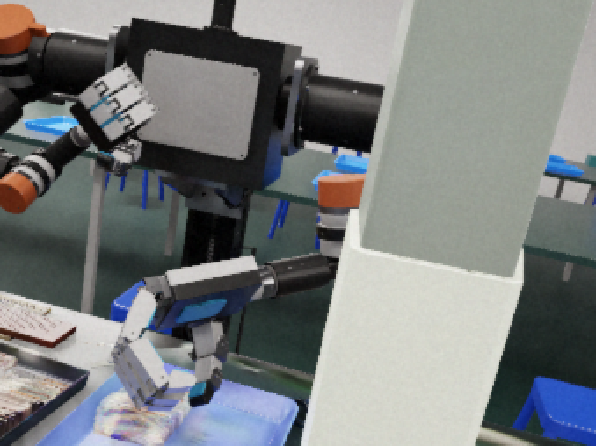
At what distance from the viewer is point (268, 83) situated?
1252 mm

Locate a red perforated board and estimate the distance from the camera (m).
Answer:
(55, 334), 1.063 m

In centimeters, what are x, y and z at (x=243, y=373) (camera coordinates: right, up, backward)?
(-9.0, -24.8, -109.9)

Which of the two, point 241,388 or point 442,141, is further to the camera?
point 241,388

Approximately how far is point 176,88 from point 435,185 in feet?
3.325

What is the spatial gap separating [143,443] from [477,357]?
61.3 centimetres

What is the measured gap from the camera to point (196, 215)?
5.301 ft

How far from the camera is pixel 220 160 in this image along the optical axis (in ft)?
4.267

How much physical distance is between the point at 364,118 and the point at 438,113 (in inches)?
36.73

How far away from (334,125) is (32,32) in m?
0.652

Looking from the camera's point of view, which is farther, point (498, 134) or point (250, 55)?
point (250, 55)

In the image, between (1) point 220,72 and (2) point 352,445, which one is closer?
(2) point 352,445

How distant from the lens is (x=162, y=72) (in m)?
1.280

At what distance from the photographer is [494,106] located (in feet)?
1.090

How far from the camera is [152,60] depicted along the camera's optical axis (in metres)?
1.278

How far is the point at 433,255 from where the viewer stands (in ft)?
1.156

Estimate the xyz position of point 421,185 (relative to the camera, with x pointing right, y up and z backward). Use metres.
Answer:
(0.062, 0.019, -0.344)

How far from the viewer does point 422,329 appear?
1.171ft

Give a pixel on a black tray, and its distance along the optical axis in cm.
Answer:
[78, 383], 93.0 cm
